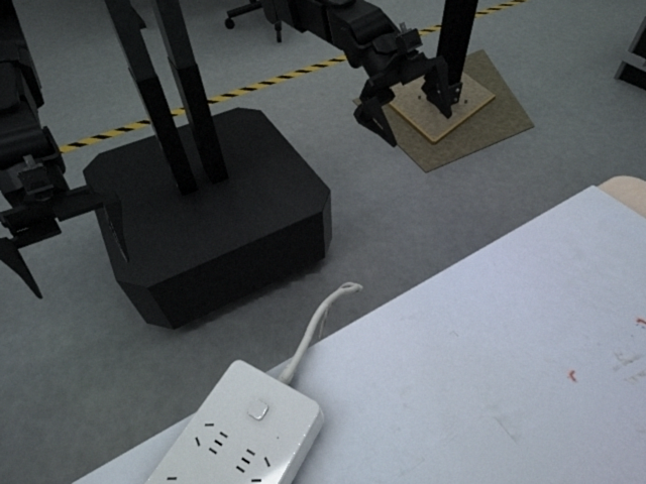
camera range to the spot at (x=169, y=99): 2.0 m
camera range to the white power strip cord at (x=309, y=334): 0.4 m
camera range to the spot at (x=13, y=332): 1.2 m
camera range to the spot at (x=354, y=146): 1.7 m
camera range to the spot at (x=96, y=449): 1.0 m
